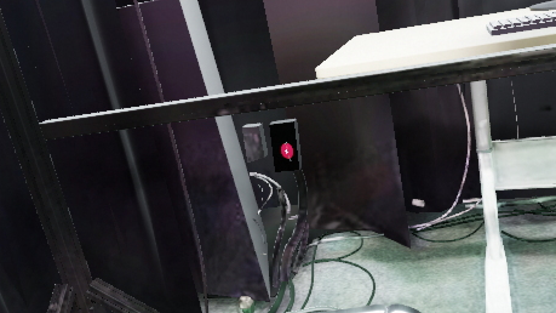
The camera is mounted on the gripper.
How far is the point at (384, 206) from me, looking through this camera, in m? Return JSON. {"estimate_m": 1.84}
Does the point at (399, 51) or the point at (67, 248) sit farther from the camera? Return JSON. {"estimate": "point at (67, 248)"}
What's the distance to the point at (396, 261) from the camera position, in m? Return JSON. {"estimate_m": 1.73}
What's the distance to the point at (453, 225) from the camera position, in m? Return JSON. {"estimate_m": 1.87}
